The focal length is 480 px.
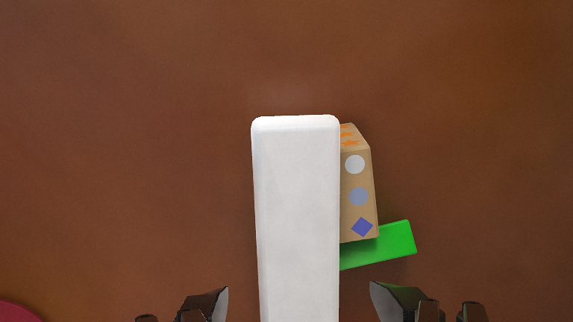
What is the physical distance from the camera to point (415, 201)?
30.7 centimetres

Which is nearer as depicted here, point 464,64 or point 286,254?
point 286,254

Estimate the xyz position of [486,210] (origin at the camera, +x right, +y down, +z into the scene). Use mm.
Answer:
(130, 32, 310)

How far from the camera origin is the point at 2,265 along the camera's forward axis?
31.3 centimetres

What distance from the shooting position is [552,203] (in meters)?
0.310

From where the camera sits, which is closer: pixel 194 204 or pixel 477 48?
pixel 477 48

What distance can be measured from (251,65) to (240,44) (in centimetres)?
1.4

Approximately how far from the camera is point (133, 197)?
30.1 cm

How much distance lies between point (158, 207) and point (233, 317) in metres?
0.094

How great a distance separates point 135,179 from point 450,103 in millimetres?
198

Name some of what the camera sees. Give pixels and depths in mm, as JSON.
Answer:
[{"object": "white rectangular block", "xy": [307, 184], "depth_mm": 230}]

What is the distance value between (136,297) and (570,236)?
292mm

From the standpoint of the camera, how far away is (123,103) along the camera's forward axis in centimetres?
28.3

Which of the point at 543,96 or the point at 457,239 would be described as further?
the point at 457,239

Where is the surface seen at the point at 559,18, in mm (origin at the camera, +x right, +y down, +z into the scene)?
(157, -82, 275)

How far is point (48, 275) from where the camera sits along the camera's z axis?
316mm

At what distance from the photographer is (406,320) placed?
16.8 cm

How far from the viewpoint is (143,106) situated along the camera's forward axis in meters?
0.284
